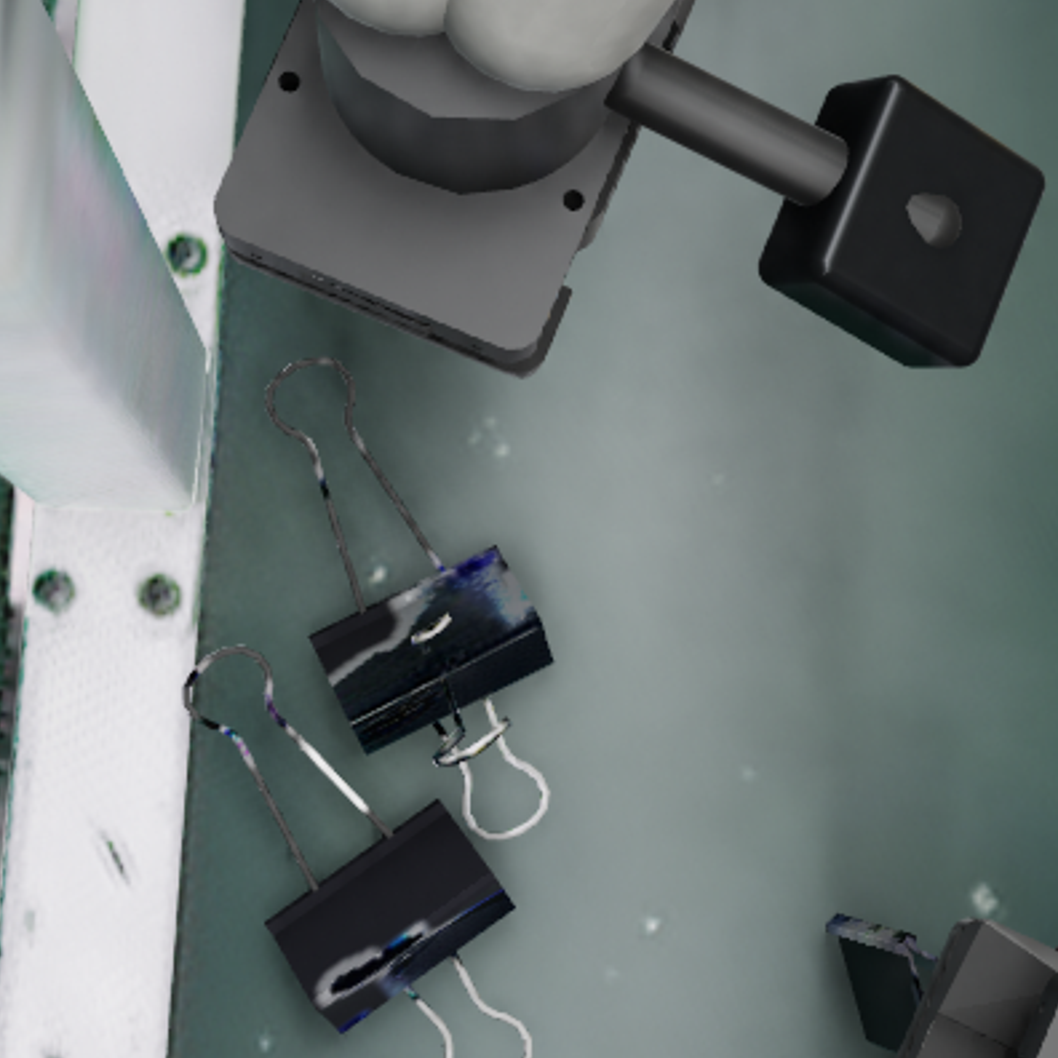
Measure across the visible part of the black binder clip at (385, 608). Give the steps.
Actual size ≈ 5.1 cm
Endpoints: (312, 645), (499, 552)
Size in pixels = √((499 − 312)² + (645 − 552)²) = 209 px
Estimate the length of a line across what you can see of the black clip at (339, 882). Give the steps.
Actual size ≈ 5.1 cm
Endpoints: (269, 930), (448, 810)
Size in pixels = √((448 − 269)² + (930 − 810)²) = 216 px
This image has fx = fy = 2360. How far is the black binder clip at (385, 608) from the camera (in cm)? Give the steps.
Depth = focal length × actual size ÷ size in pixels = 2360 × 5.1 ÷ 209 = 57.6 cm
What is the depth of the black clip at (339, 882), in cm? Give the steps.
Depth = focal length × actual size ÷ size in pixels = 2360 × 5.1 ÷ 216 = 55.7 cm
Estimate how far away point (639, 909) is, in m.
0.58
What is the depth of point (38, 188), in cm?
34.7
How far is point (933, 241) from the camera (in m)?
0.43
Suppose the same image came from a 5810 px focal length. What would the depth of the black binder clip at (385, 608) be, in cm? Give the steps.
Depth = focal length × actual size ÷ size in pixels = 5810 × 5.1 ÷ 209 = 141.8 cm
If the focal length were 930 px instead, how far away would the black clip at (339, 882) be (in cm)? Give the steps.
Depth = focal length × actual size ÷ size in pixels = 930 × 5.1 ÷ 216 = 22.0 cm
